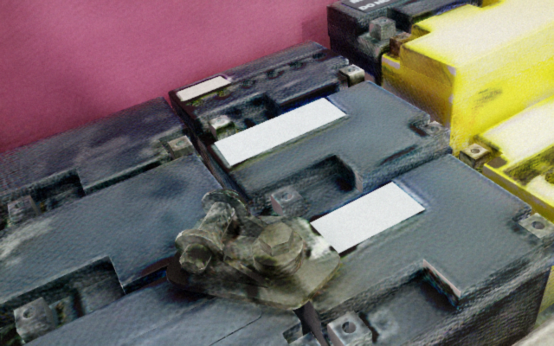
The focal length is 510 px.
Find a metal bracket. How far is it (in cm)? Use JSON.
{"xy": [255, 245], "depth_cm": 18.7}
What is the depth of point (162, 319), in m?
0.18
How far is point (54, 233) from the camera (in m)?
0.22
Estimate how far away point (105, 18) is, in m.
0.30
